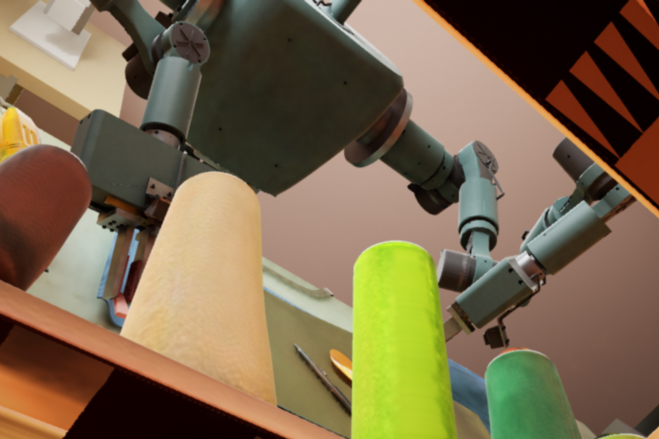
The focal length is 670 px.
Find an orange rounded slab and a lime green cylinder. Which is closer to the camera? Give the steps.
Orange rounded slab: at (347, 368), depth ≈ 98.2 cm
Lime green cylinder: at (384, 340), depth ≈ 33.0 cm
Comparison: 33.0 < 98.2
Closer: lime green cylinder
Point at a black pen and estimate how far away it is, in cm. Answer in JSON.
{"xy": [346, 406], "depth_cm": 89.2}
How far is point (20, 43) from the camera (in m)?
1.705
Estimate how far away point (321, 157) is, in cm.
114.9
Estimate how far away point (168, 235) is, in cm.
30.9
